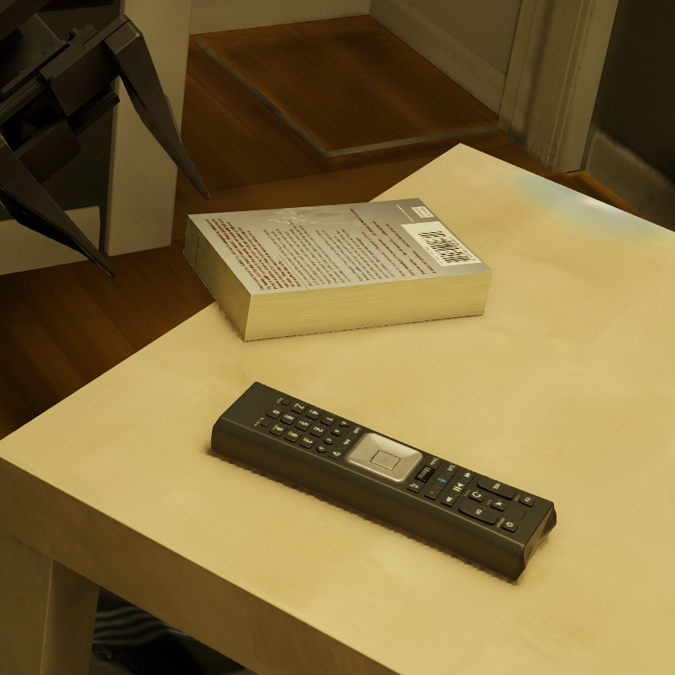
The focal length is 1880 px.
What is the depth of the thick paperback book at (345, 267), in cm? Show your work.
Real size: about 18.2 cm
Edges: (201, 278), (481, 258)
Apparent size = sqrt((481 - 201)^2 + (278 - 258)^2) = 281 px
Depth = focal length * real size / apparent size = 1880 * 18.2 / 281 = 121.8 cm
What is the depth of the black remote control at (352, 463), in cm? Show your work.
Real size: about 18.8 cm
Edges: (226, 409), (540, 544)
Apparent size = sqrt((540 - 226)^2 + (544 - 409)^2) = 342 px
Depth = focal length * real size / apparent size = 1880 * 18.8 / 342 = 103.3 cm
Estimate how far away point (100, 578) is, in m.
1.012
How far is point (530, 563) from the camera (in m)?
1.011
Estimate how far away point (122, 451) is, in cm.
103.5
